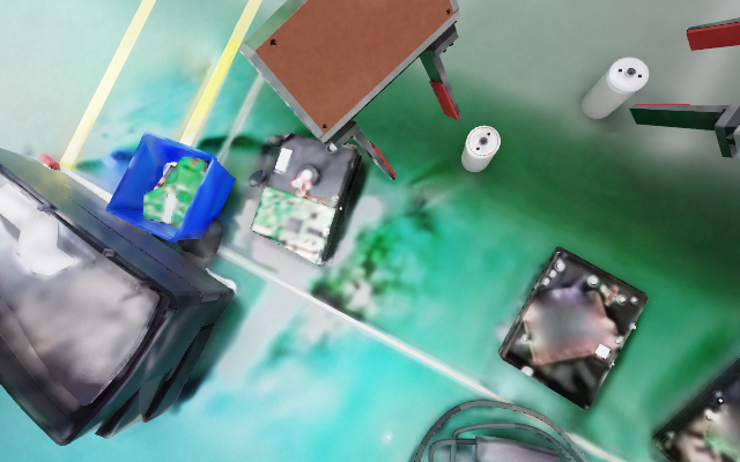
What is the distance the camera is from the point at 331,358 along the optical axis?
0.422m

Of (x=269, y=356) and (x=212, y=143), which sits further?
(x=212, y=143)

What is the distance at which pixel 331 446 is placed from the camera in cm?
41.0

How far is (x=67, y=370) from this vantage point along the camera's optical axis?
0.357 metres

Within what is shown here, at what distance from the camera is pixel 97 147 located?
20.06 inches

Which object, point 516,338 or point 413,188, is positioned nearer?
point 516,338

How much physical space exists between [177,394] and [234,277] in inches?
6.26

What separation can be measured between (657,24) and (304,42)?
433 mm

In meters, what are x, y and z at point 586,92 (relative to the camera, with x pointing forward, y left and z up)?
(0.412, -0.257, 0.164)

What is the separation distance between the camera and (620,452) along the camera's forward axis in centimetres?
36.4

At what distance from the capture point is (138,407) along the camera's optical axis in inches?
15.09

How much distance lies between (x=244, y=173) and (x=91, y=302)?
22.0 cm

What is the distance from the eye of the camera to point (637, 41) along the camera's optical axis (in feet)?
1.345

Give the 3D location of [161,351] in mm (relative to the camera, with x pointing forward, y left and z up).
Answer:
(358, 214, -124)

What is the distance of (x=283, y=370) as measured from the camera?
0.429m

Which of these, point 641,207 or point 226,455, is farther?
point 226,455

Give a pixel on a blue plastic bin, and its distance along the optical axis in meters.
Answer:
(152, 158), 0.450 meters

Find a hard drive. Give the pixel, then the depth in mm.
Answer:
(577,298), 373 mm

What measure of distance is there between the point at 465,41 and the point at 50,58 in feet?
2.061

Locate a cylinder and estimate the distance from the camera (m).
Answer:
(474, 155), 0.364 m
